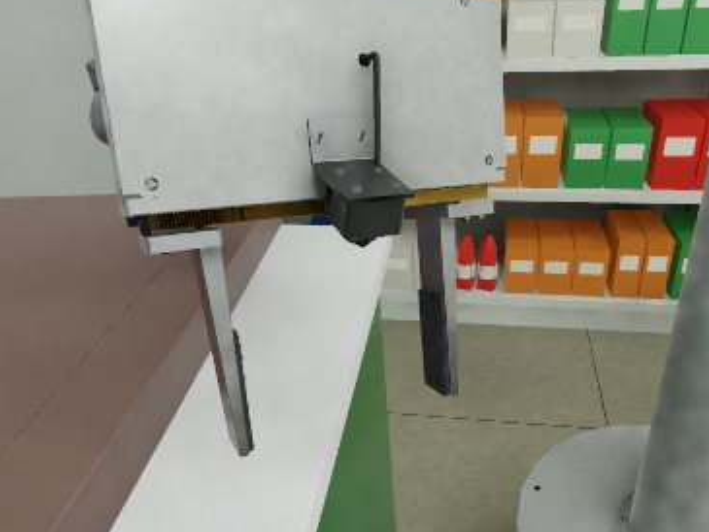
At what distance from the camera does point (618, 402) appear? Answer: 150.5 cm
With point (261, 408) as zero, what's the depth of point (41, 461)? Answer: -8.4 cm
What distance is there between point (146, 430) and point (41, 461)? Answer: 6.3 cm
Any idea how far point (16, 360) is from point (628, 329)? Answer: 177.6 cm
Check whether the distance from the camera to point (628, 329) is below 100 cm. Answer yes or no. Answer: No
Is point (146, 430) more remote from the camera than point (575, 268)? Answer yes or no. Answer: No
